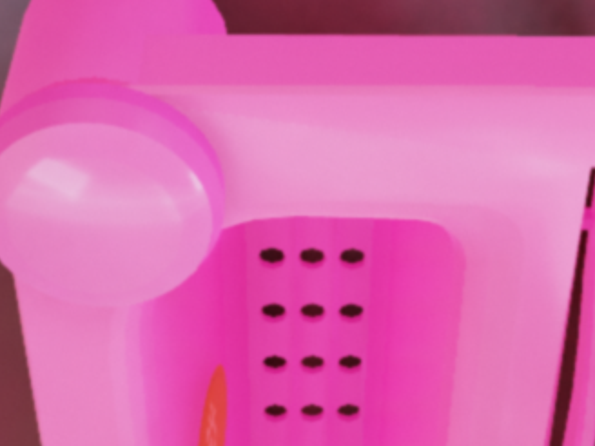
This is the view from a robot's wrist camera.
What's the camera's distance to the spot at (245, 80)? 17.1 centimeters
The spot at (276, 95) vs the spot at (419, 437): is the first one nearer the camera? yes
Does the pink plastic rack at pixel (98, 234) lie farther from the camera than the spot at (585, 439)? no
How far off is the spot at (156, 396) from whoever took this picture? 20.8 centimeters
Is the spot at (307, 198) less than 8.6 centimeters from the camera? no
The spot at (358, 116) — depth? 17.2 centimeters
